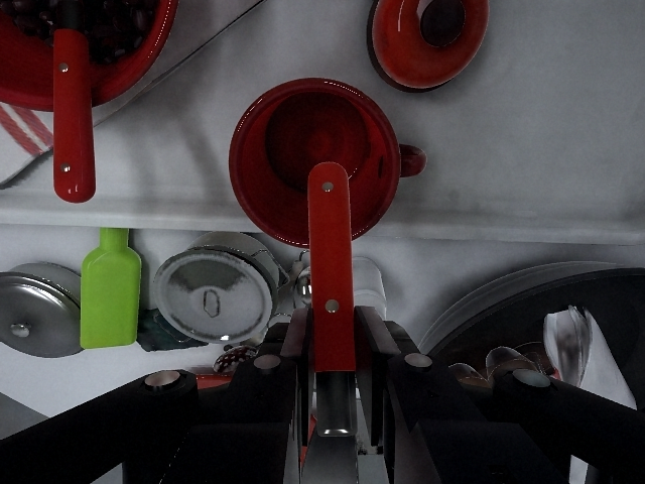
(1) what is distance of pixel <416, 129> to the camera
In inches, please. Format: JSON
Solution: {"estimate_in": 9.1}
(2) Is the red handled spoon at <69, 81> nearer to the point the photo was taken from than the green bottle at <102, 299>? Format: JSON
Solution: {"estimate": true}
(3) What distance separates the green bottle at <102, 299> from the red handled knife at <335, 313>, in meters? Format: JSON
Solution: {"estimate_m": 0.250}
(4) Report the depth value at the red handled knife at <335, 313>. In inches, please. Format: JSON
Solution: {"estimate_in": 4.1}
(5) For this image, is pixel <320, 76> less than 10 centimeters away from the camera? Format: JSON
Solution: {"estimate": false}
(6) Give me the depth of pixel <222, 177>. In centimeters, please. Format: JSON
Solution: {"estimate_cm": 24.9}
